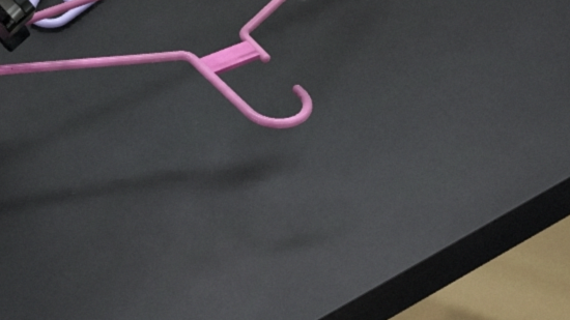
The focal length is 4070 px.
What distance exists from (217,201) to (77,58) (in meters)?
0.191

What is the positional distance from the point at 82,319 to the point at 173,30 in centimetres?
32.7

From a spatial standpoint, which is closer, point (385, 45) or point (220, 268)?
point (220, 268)

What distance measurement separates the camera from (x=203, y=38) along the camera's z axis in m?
3.180

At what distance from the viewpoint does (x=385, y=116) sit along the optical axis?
3.124 metres

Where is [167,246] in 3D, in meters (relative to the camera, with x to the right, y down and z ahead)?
(-0.087, 0.064, 3.007)

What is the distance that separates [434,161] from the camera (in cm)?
309.0

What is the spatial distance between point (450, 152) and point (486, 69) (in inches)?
3.99

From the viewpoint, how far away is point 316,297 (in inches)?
117.17

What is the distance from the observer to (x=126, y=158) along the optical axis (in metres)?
3.075

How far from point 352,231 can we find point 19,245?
9.78 inches

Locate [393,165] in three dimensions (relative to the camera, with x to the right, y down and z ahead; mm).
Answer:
(82, 4, 3084)

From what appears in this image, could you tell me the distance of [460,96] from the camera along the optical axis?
314.5 centimetres

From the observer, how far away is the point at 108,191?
10.001 ft

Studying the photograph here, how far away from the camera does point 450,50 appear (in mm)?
3185
